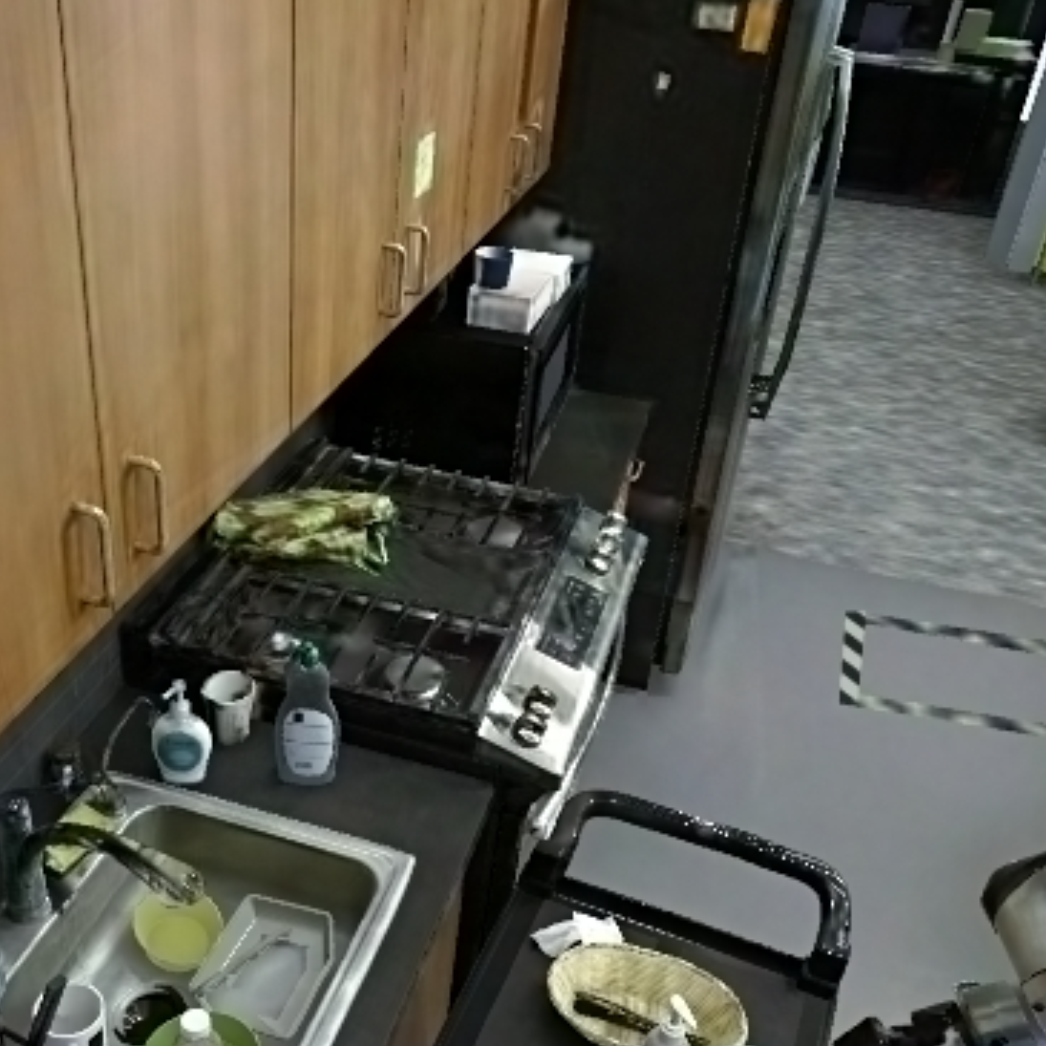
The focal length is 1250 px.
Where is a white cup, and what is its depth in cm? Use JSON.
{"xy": [224, 697], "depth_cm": 190.1}
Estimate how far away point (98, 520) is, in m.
1.11
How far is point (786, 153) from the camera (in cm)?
258.0
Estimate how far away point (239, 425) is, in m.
1.43
